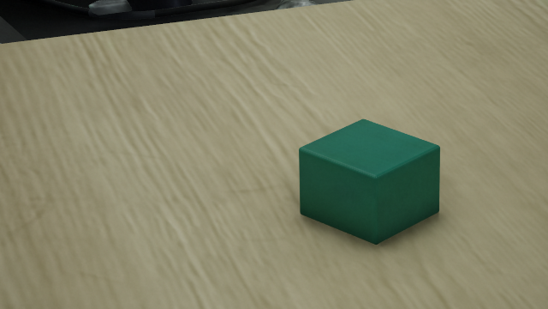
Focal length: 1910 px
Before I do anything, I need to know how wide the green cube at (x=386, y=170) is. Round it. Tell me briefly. The physical width of the green cube at (x=386, y=170) comes out to 0.05 m.
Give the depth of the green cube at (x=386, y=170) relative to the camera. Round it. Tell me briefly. The green cube at (x=386, y=170) is at a depth of 0.61 m.
